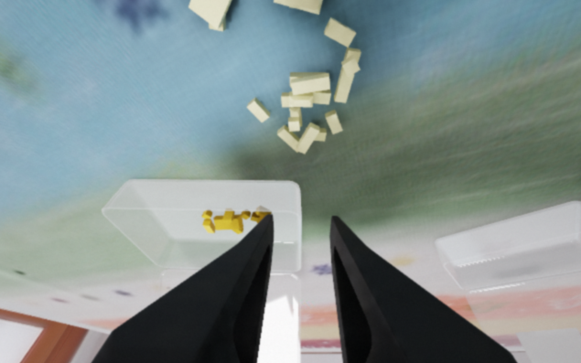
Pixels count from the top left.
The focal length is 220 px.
between the surface at (x=102, y=312) and the surface at (x=12, y=78) which is further from camera
Return JSON.
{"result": "surface at (x=102, y=312)"}
Estimate the distance from the camera to the cream block at (x=323, y=80). Measure in centimeters. Return JSON.
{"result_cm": 7.0}
Depth-wise, the surface at (x=383, y=287) or the surface at (x=546, y=137): which comes first? Return JSON.
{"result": "surface at (x=383, y=287)"}
